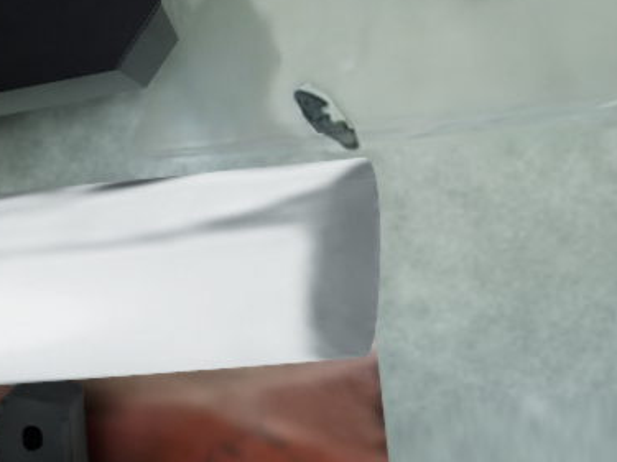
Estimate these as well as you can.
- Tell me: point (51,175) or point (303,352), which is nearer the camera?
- Point (303,352).
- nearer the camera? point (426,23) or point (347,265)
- Point (347,265).
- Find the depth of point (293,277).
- Around 9.3 centimeters.
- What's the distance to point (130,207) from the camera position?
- Around 9.1 centimeters.
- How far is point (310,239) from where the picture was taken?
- Around 9.4 centimeters.
